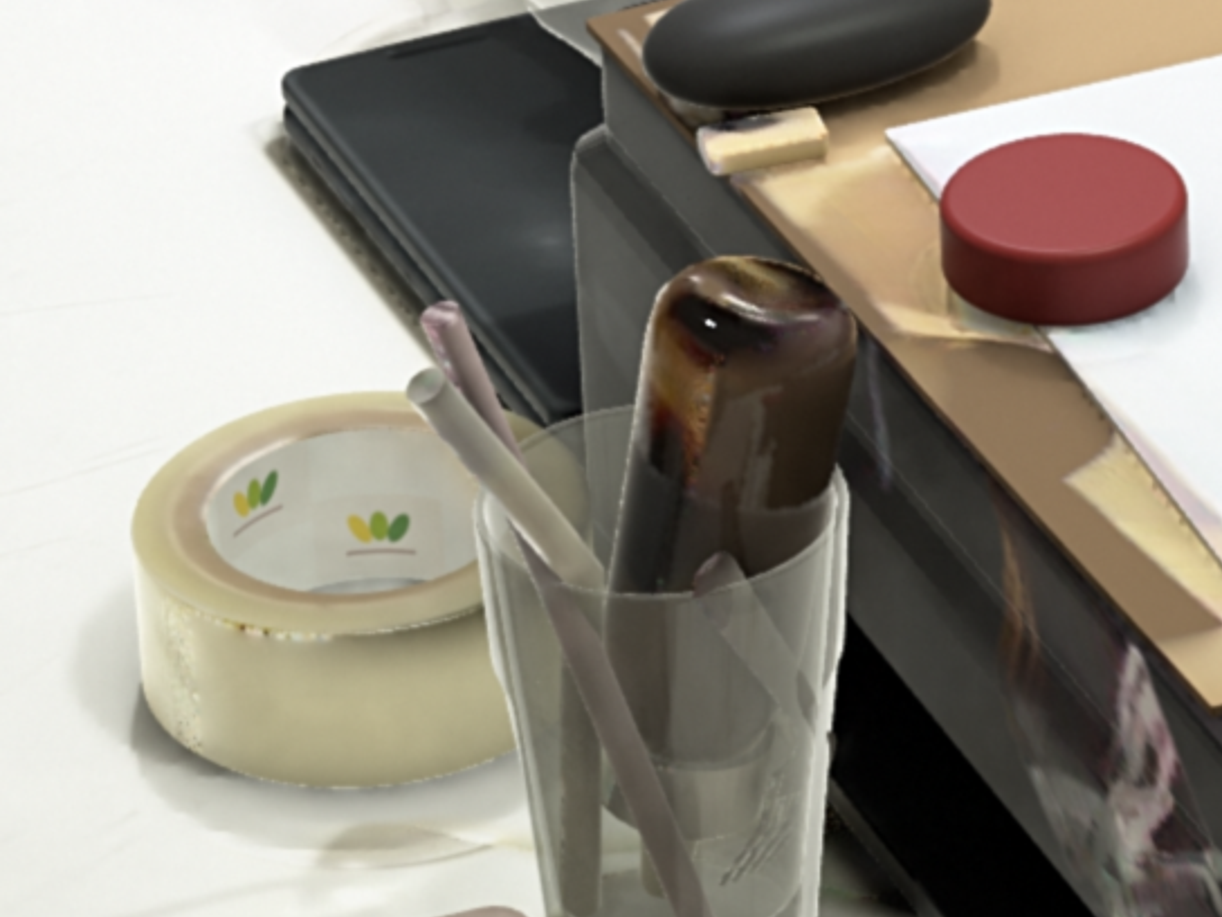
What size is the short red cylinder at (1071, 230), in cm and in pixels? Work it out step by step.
Physical span ≈ 5.8 cm
Edges: (938, 230), (1188, 230)
Span in the image = 1188 − 938 = 250 px
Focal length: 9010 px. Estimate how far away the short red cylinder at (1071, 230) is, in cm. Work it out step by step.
Depth = focal length × physical span ÷ span in the image = 9010 × 5.8 ÷ 250 = 209.0 cm
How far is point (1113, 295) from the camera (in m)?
2.09
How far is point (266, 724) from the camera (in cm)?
220.1
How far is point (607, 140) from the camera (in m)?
2.25
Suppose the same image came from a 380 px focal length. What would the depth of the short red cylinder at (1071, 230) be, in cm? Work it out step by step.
Depth = focal length × physical span ÷ span in the image = 380 × 5.8 ÷ 250 = 8.8 cm
